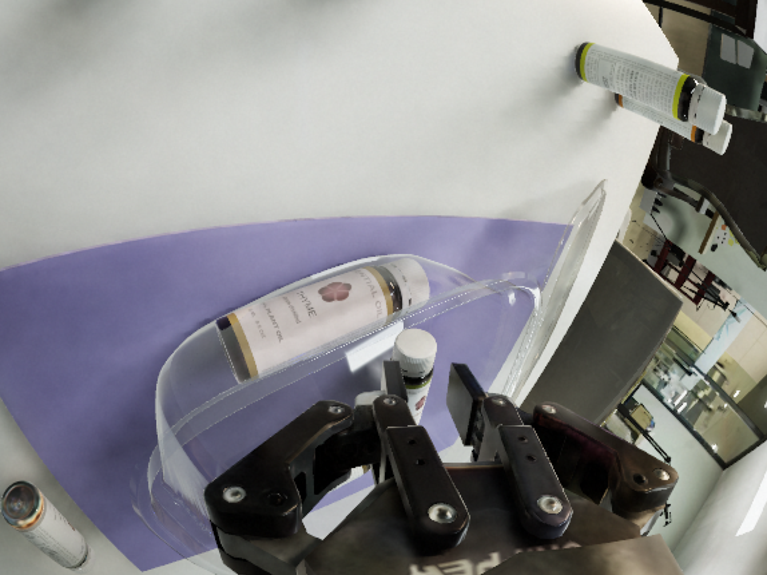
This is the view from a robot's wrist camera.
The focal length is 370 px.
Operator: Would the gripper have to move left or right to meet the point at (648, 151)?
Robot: Easy: right.
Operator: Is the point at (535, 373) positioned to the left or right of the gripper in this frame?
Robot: Looks like right.
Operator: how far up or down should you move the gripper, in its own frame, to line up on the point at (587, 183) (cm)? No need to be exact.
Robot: Nudge it 11 cm up.
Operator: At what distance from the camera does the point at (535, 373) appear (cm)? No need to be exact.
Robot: About 41 cm.
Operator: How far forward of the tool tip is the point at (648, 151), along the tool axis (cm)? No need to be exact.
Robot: Approximately 12 cm.
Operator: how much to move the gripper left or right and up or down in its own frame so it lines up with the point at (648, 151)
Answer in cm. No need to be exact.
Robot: The gripper should go 23 cm to the right and 16 cm up.
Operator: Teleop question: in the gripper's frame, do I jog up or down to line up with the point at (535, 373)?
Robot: The gripper should go down.
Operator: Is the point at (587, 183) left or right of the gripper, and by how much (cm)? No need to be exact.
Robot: 13 cm to the right or so.
